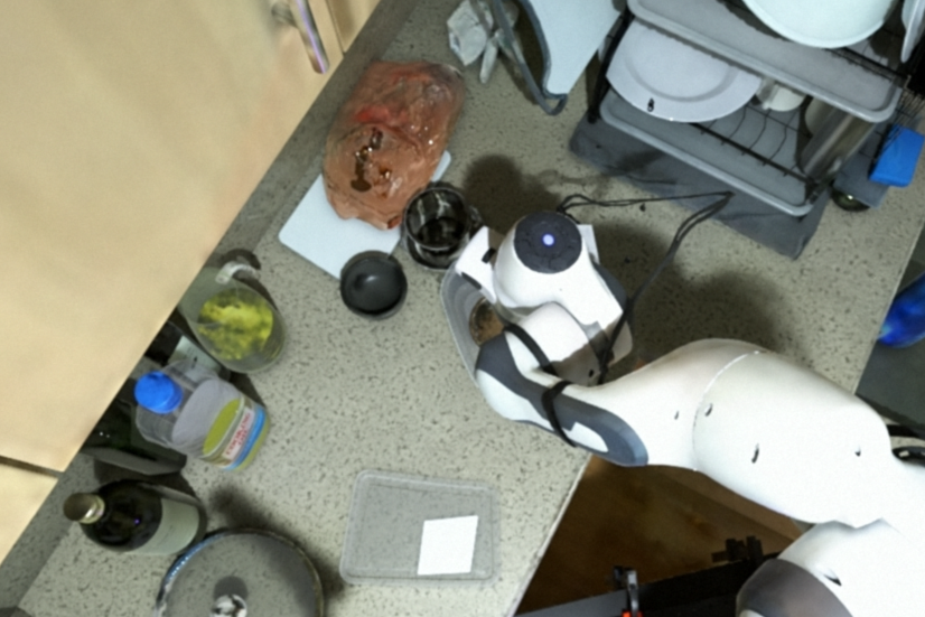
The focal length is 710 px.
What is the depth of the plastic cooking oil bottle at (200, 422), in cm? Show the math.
Real size ≈ 10.4 cm
Edges: (183, 453), (226, 381)
Apparent size = √((226 - 183)² + (453 - 381)²) = 84 px
Depth = focal length × real size / apparent size = 710 × 10.4 / 84 = 87.9 cm
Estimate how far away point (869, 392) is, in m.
1.296
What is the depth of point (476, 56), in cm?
122.7
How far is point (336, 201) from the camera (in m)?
1.122
